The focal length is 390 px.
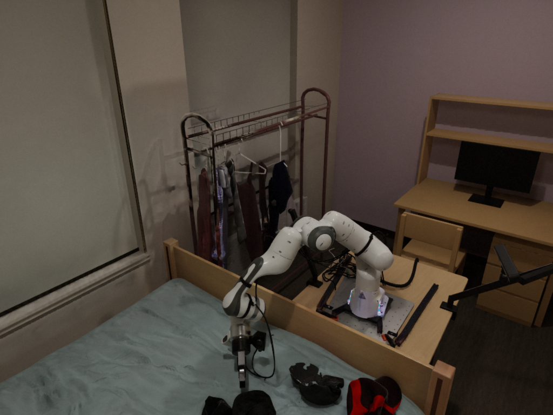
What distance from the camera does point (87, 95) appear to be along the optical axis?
210.4 centimetres

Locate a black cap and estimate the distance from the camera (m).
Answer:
(323, 394), 1.451 m

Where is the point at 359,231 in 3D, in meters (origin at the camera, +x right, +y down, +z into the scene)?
(0.347, 0.101, 1.644)

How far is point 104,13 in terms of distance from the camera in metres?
2.009

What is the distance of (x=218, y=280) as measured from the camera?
208.8 centimetres

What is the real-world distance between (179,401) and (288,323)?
1.885ft

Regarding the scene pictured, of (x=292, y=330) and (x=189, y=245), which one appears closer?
(x=292, y=330)

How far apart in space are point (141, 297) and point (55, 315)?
0.568 meters

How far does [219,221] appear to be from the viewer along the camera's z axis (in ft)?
8.488

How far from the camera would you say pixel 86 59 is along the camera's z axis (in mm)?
2053

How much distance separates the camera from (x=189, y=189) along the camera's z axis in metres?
2.561

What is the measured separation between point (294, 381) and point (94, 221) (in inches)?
59.44

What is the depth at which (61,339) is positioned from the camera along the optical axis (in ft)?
7.405

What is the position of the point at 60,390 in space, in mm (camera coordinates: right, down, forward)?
(-853, 723, 1550)

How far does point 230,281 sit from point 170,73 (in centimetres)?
132.3

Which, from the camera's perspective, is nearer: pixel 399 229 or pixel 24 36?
pixel 24 36

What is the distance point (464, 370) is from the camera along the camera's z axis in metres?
2.647

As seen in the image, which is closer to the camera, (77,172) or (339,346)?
(339,346)
